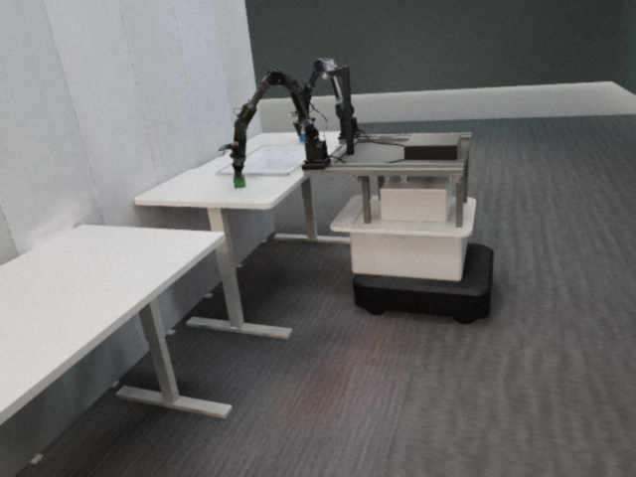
Could you estimate how far point (26, 323) is from the camera? No need to be exact. Spell it out. One hundred thirty centimetres
Depth of point (214, 364) from the viewer? No need to be exact. Spell it out. Two hundred thirty-one centimetres
closer one? point (218, 369) / point (294, 417) Point (294, 417)
In three-dimensional space, how far apart are point (207, 376) and point (26, 323)? No need to be exact. Spell it out. One hundred five centimetres
How far back from the lens is point (600, 332)? No need to be exact. Spell it out. Two hundred twenty-seven centimetres
